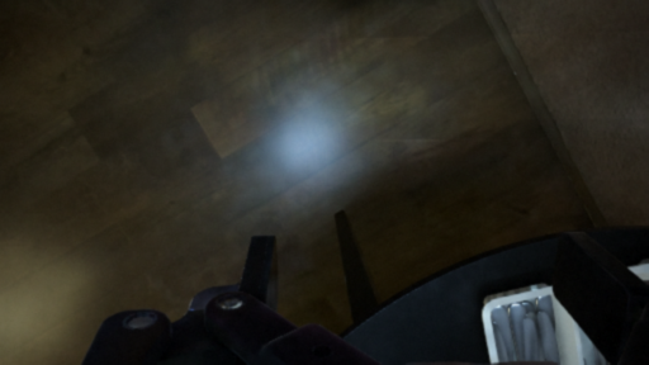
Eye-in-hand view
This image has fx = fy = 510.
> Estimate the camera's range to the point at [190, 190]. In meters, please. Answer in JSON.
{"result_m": 1.31}
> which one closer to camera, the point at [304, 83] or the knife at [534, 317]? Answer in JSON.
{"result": "knife at [534, 317]"}
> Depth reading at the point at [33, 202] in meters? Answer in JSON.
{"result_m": 1.31}
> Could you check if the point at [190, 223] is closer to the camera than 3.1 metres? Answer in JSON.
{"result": true}
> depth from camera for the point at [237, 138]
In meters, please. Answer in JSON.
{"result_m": 1.30}
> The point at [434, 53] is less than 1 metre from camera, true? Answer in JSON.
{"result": false}
